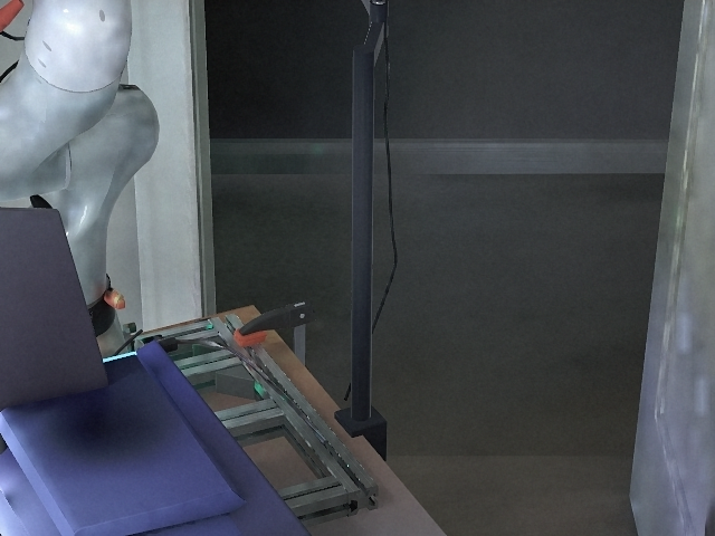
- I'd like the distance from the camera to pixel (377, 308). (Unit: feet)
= 14.3
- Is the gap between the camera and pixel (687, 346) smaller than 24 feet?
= Yes
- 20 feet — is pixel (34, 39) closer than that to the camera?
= Yes
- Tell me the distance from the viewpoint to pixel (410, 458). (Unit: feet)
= 12.9
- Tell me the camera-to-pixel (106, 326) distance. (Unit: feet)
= 8.7
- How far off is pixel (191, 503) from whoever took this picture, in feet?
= 7.2
